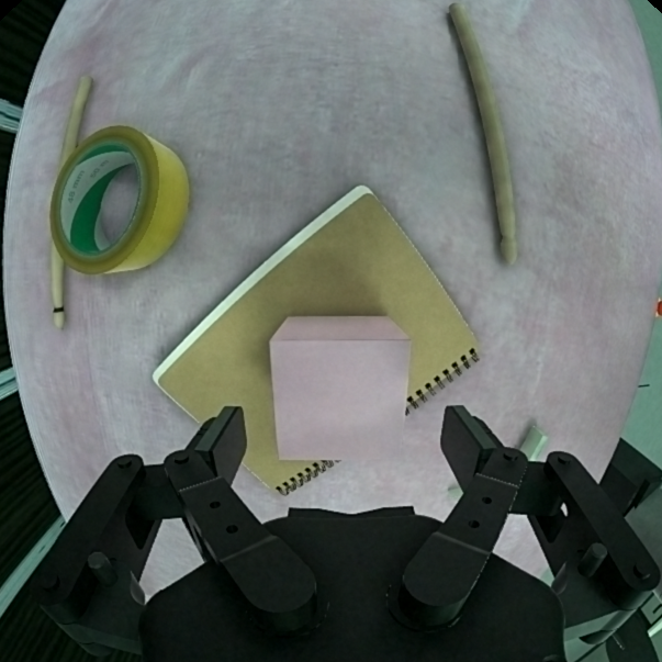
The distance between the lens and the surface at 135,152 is 159 millimetres.
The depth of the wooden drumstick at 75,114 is 177 millimetres.
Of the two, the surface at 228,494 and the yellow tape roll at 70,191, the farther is the yellow tape roll at 70,191.
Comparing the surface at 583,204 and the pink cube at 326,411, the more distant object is the surface at 583,204.
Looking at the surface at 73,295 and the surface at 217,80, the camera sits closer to the surface at 217,80.
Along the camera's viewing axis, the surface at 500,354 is 236 millimetres out.
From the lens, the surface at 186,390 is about 226 millimetres away.
